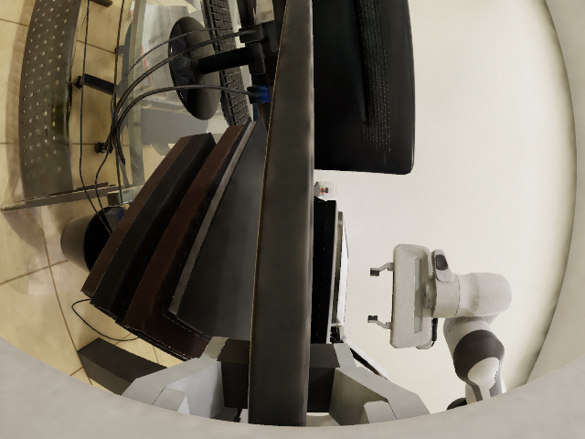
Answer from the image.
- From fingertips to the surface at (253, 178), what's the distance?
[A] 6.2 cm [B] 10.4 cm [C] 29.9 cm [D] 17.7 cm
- [C]
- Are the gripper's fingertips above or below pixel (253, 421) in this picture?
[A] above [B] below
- [A]
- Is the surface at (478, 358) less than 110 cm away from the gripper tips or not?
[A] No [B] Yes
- [B]
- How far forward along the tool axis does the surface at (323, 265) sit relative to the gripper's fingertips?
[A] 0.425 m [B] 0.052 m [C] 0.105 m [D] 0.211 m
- [A]
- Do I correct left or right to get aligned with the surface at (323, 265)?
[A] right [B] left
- [A]
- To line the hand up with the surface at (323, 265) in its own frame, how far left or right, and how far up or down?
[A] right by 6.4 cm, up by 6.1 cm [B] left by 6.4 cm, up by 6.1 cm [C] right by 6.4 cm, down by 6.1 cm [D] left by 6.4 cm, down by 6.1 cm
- [C]
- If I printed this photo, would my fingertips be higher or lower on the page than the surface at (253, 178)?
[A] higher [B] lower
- [B]
